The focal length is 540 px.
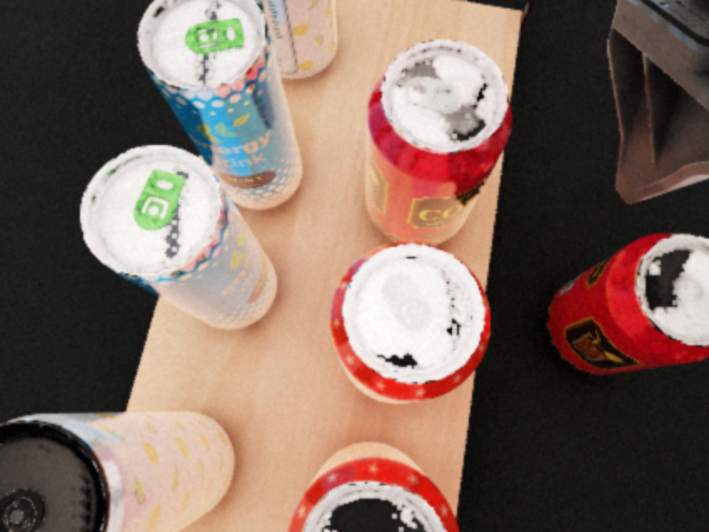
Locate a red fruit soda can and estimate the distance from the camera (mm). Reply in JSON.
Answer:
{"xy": [409, 319], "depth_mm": 206}

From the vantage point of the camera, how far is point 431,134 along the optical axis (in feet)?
0.744

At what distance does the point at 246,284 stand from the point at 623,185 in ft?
0.575

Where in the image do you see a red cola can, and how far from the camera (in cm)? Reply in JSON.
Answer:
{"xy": [422, 117], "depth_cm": 22.8}

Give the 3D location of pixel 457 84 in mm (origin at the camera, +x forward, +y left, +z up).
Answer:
(232, -45, 79)

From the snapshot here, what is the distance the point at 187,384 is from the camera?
0.318 m

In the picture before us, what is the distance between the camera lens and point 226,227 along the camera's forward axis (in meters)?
0.209

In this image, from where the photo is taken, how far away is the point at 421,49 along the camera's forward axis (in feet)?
0.773

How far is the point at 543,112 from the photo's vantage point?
1.341ft

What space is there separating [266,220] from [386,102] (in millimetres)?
140

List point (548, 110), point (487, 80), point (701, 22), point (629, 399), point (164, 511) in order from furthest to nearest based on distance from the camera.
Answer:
point (548, 110)
point (629, 399)
point (487, 80)
point (164, 511)
point (701, 22)

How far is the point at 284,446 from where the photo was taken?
30.8 cm

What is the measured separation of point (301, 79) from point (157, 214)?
201mm

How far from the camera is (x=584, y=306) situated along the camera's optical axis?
0.958ft

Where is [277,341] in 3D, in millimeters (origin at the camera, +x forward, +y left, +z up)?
(324, 46, -45)

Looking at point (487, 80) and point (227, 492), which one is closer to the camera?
point (487, 80)

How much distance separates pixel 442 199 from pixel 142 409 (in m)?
0.209

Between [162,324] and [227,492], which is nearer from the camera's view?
[227,492]

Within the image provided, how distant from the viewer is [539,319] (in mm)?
368
